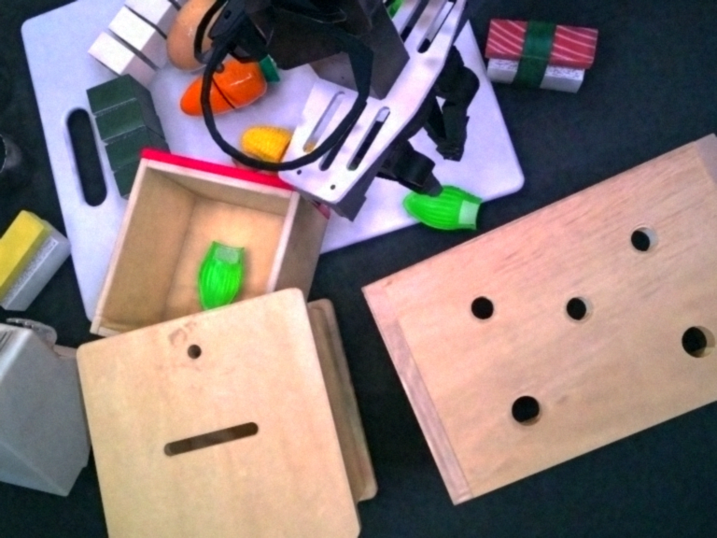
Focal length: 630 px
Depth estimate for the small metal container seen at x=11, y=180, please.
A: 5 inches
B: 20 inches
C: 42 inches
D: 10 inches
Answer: B
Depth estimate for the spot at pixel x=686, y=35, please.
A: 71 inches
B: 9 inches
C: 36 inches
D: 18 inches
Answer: D
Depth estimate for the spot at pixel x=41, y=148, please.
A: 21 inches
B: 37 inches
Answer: A
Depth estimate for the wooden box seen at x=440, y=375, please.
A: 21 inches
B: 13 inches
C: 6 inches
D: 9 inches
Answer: B
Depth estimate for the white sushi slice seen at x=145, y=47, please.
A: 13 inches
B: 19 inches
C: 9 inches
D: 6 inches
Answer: B
